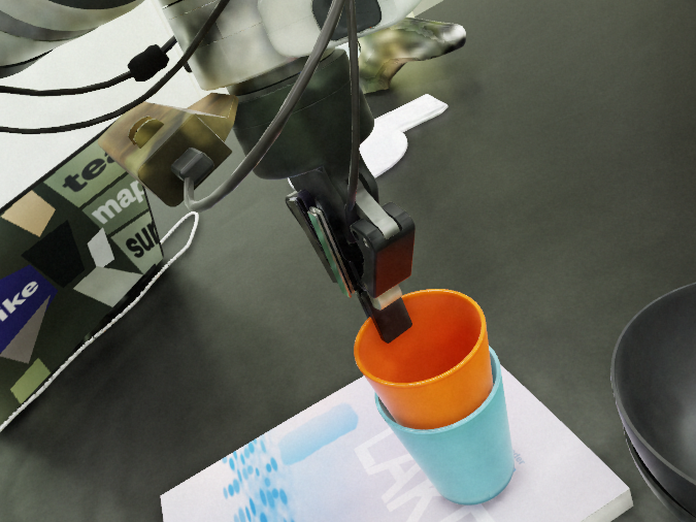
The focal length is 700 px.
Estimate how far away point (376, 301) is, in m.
0.41
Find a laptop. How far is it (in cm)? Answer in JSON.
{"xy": [18, 339], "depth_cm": 72.2}
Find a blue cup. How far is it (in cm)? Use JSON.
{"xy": [484, 437], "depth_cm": 40.1}
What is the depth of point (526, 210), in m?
0.73
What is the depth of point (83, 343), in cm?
81.1
